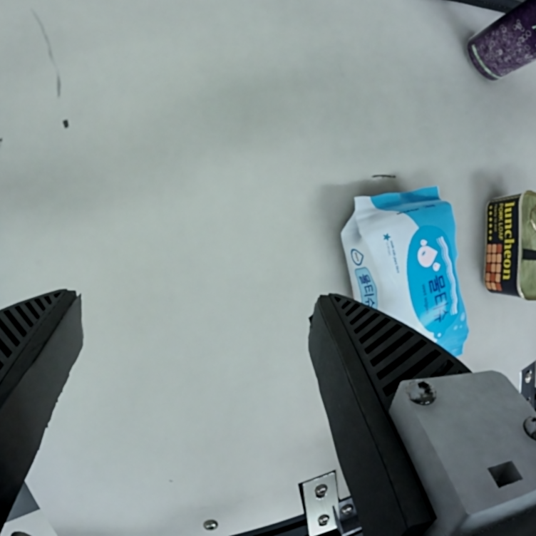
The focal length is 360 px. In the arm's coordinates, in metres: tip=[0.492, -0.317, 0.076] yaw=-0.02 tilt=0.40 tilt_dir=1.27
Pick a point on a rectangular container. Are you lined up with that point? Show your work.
Rectangular container: pixel (527, 227)
Spot straight below the gripper: (189, 286)
Offset right in the image ≈ 0.287 m
Offset up in the image ≈ 0.061 m
Image right, in the arm's axes = (cos(yaw), sin(yaw)) = (cos(-0.02), sin(-0.02)) = (1.000, -0.020)
Image up, in the arm's axes = (-sin(yaw), cos(yaw)) = (0.020, 1.000)
Move = offset right · image right + offset up · image up = 0.287 · (1.000, -0.020) + 0.061 · (0.020, 1.000) = (0.288, 0.055) m
New position = tip + move = (0.492, -0.317) + (0.288, 0.055) = (0.780, -0.262) m
Length of the move = √(0.288² + 0.055²) = 0.293 m
Lined up (within 0.02 m)? 0.293 ≥ 0.02, so no
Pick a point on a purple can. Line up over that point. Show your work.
Purple can: pixel (506, 41)
Spot straight below the gripper: (189, 286)
Offset right in the image ≈ 0.278 m
Offset up in the image ≈ 0.242 m
Image right, in the arm's axes = (cos(yaw), sin(yaw)) = (cos(-0.02), sin(-0.02)) = (1.000, -0.020)
Image up, in the arm's axes = (-sin(yaw), cos(yaw)) = (0.020, 1.000)
Move = offset right · image right + offset up · image up = 0.278 · (1.000, -0.020) + 0.242 · (0.020, 1.000) = (0.283, 0.236) m
New position = tip + move = (0.492, -0.317) + (0.283, 0.236) = (0.775, -0.081) m
Length of the move = √(0.283² + 0.236²) = 0.368 m
Already lined up (within 0.02 m)? 0.368 ≥ 0.02, so no
